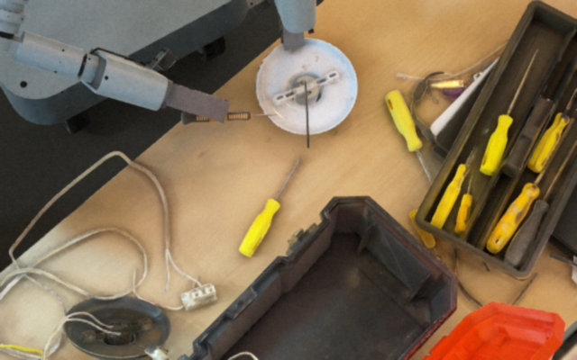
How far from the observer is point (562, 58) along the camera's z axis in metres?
1.886

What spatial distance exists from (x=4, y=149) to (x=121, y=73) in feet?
3.411

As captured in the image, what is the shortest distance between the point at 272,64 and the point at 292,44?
4.1 cm

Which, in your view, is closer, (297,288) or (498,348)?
(498,348)

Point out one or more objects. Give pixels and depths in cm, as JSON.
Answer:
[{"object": "yellow screwdriver", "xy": [546, 142], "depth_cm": 183.6}, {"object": "white cable", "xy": [17, 278], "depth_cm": 179.3}, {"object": "white connector", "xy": [196, 298], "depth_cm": 178.0}]

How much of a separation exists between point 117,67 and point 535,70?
60.8cm

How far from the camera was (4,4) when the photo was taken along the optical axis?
1.654m

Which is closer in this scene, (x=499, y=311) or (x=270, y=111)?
(x=499, y=311)

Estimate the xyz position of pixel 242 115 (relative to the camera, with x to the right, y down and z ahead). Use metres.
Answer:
(-0.062, -0.087, 1.793)

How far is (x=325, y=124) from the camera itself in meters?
1.849

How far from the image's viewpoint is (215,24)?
7.975ft

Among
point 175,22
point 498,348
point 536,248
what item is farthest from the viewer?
point 175,22

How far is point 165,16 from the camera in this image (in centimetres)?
235.8

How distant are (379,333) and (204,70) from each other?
3.393 ft

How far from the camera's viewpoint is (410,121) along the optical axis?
187.5 cm

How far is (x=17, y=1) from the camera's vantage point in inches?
65.18

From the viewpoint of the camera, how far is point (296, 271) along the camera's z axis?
1.749m

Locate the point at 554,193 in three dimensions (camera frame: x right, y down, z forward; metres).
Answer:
(0.369, 0.018, 1.836)
